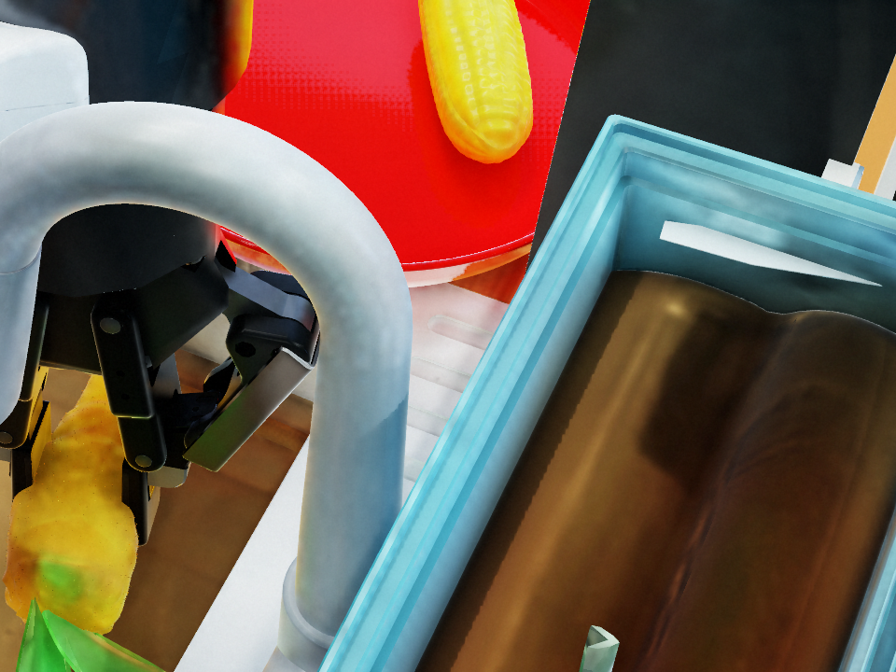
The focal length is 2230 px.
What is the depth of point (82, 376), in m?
0.782
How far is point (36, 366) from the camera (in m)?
0.624
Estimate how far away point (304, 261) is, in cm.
43.4
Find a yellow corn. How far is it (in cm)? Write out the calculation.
Pixel: (480, 47)
Opposite edges: (431, 86), (528, 70)
Apparent span = sqrt((528 - 431)^2 + (86 - 70)^2) = 98 px
Real span ≈ 3.2 cm
Distance = focal length * real span / apparent span = 2230 * 3.2 / 98 = 72.8 cm
